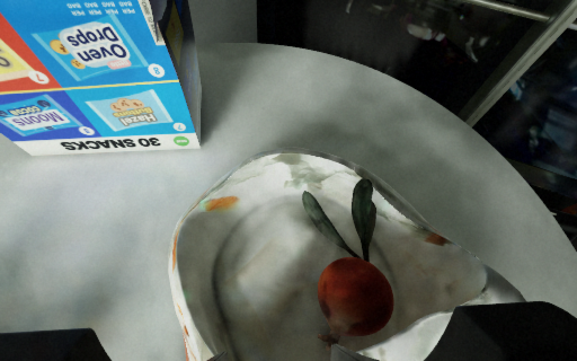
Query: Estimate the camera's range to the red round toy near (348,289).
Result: Depth: 9 inches.
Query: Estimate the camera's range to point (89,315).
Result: Depth: 10 inches.
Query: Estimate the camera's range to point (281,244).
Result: Depth: 12 inches.
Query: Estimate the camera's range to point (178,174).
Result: Depth: 15 inches.
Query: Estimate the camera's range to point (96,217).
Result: Depth: 13 inches.
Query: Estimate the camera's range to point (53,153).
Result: Depth: 14 inches.
